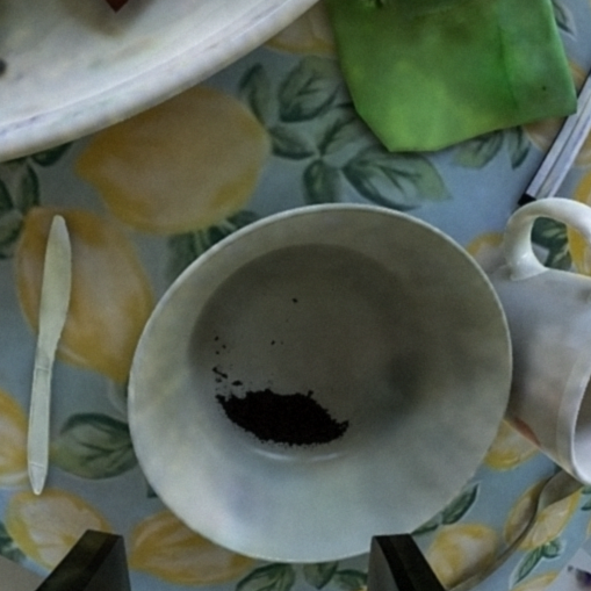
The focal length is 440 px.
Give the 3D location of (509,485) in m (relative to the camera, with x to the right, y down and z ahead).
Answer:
(0.147, 0.130, 0.261)

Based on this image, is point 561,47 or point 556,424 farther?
point 561,47

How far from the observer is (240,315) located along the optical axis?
0.657ft

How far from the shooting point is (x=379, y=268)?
0.199 m

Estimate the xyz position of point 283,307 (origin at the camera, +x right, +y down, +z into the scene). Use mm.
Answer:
(-5, 5, 203)

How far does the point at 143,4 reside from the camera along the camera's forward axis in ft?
0.511

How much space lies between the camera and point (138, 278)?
0.194 metres

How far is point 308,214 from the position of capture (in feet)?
0.447

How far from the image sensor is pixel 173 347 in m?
0.168

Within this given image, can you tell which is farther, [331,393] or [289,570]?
[289,570]

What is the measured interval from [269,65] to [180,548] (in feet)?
0.874

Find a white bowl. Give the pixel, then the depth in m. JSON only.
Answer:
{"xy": [318, 276], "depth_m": 0.203}

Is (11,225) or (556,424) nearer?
(556,424)

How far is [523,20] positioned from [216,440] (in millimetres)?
254

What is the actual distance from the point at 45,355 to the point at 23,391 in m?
0.028

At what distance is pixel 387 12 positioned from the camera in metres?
0.178

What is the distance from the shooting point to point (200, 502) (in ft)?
0.536

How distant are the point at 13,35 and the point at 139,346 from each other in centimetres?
15.7
